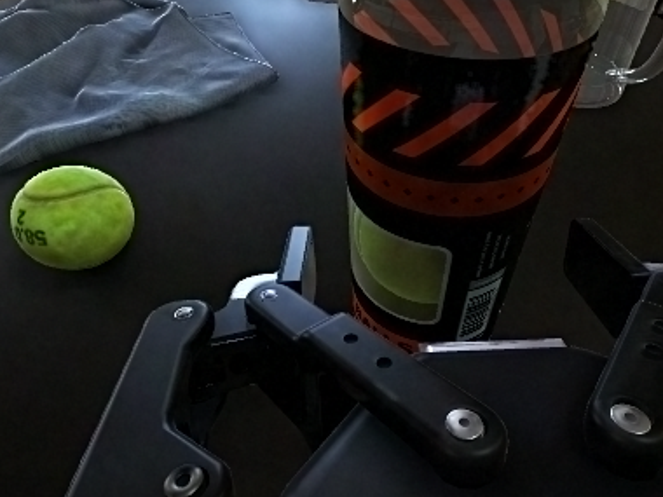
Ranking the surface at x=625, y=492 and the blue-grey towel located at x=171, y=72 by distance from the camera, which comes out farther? blue-grey towel located at x=171, y=72
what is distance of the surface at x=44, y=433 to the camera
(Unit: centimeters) 26.0
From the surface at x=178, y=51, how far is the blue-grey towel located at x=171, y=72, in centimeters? 4.1
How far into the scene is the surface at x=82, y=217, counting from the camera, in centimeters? 28.7
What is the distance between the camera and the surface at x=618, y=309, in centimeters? 12.2
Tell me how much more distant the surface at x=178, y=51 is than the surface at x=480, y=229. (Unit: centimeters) 35.5
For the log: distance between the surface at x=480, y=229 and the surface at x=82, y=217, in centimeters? 24.0
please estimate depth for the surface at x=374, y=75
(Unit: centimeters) 11.8
